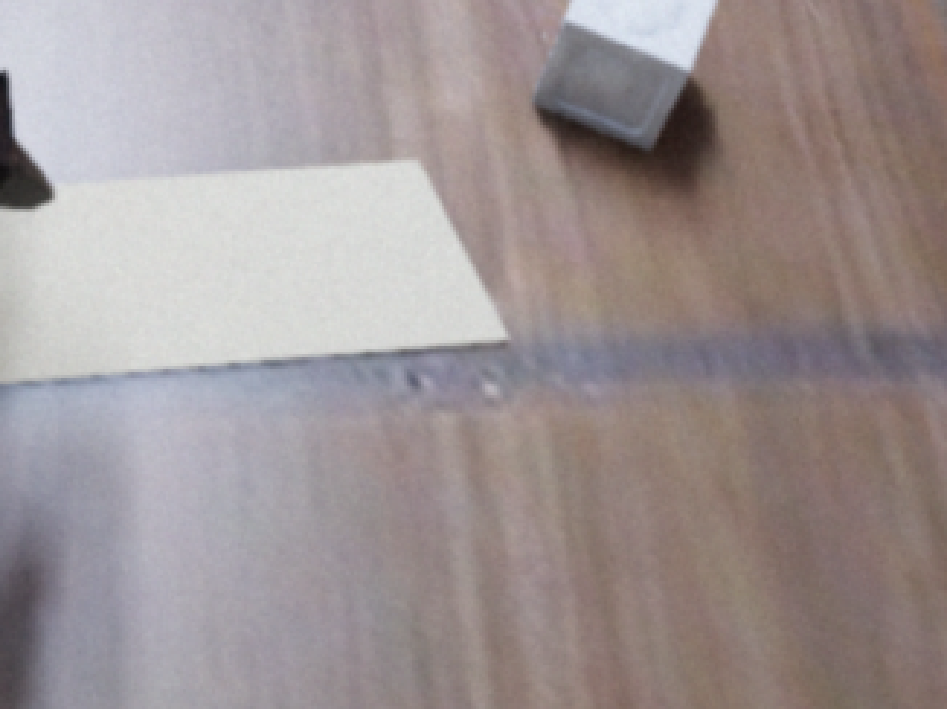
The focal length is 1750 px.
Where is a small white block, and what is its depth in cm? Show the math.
Location: (596, 71)
Edges: (566, 17), (691, 68)
Size in pixels = √((691 − 566)² + (68 − 17)²) = 135 px
Actual size ≈ 5.2 cm
Distance = focal length × actual size / size in pixels = 1750 × 5.2 / 135 = 67.4 cm
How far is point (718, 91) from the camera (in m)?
0.741
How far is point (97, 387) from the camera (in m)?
0.619
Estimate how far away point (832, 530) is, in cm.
63.8
